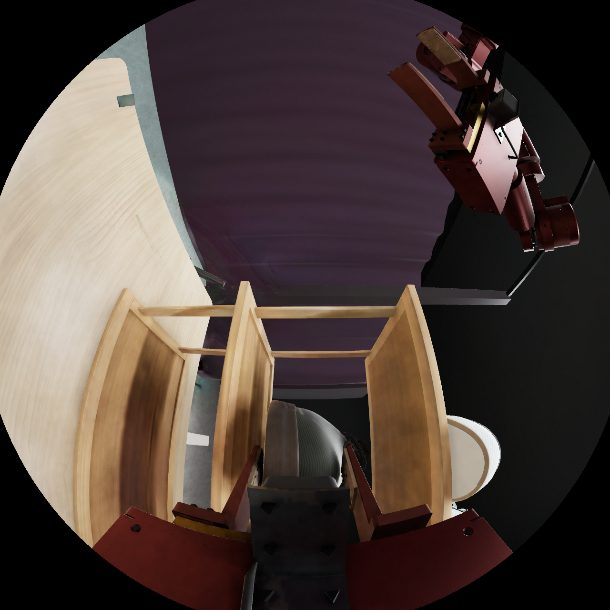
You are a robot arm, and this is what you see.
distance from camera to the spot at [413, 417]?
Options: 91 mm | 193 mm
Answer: 193 mm
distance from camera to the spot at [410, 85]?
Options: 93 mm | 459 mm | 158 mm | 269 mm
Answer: 93 mm
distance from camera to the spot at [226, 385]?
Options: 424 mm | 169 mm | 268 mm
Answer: 169 mm
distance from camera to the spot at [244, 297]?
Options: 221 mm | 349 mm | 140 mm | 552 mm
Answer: 221 mm
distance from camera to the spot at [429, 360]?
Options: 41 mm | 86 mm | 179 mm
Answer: 179 mm
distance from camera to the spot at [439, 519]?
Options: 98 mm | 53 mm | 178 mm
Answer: 98 mm
